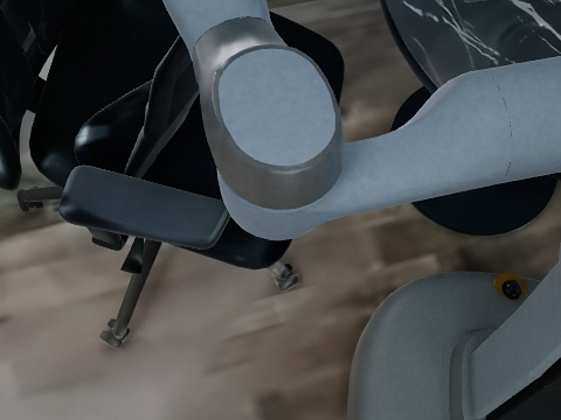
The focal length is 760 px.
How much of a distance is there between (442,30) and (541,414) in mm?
657

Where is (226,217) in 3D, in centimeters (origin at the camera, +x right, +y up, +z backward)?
(-8.0, -1.1, -112.0)

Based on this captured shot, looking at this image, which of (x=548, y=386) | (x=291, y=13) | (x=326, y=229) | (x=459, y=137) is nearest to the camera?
(x=459, y=137)

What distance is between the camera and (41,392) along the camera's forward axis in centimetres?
161.6

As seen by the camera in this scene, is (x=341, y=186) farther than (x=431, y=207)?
No

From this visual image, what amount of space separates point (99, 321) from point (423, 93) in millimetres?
986

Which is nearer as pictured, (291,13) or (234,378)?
(234,378)

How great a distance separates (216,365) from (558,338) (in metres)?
0.833

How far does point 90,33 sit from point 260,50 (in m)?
0.975

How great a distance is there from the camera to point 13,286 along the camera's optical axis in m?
1.694

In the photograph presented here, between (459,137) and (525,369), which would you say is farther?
(525,369)

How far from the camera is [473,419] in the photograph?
1358mm

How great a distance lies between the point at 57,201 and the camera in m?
1.781

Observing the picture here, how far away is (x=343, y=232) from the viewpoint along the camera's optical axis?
183.3 cm

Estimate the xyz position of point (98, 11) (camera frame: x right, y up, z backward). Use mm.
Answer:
(-342, 375, -1434)

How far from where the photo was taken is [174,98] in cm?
112.7

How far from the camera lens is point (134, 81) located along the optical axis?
1389 mm

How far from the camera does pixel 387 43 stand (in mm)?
2057

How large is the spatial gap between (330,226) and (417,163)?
1.291 m

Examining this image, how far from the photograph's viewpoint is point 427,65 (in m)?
1.178

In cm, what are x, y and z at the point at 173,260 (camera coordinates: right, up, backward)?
(-24.7, -11.7, -175.8)

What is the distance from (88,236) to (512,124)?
1.369m

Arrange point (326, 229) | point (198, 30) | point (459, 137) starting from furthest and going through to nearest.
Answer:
point (326, 229), point (198, 30), point (459, 137)
